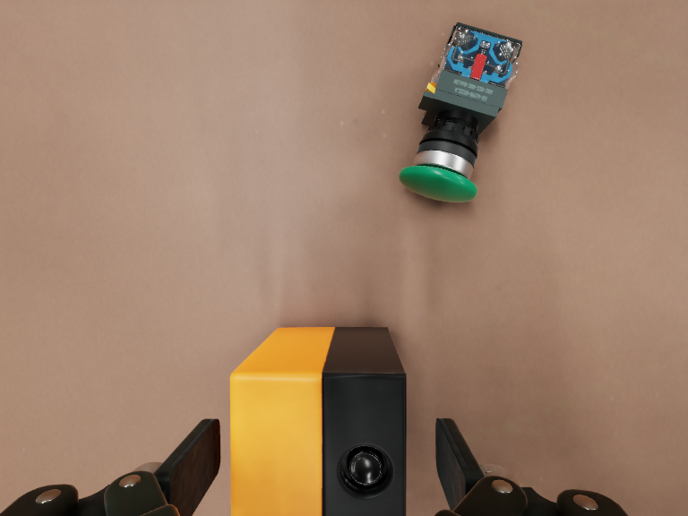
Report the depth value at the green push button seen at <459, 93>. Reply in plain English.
The green push button seen at <459, 93> lies at roughly 16.7 cm from the camera.

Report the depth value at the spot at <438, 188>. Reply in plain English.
The spot at <438, 188> lies at roughly 17.1 cm from the camera.

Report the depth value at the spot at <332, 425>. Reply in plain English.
The spot at <332, 425> lies at roughly 12.6 cm from the camera.

